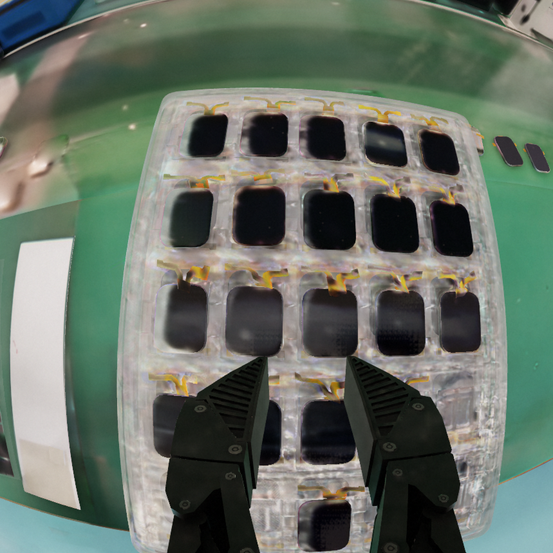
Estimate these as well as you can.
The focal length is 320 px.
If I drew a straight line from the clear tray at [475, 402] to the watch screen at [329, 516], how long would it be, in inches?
5.2 inches
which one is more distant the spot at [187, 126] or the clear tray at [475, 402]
The spot at [187, 126]
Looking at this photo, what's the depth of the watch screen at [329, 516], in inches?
6.6 inches
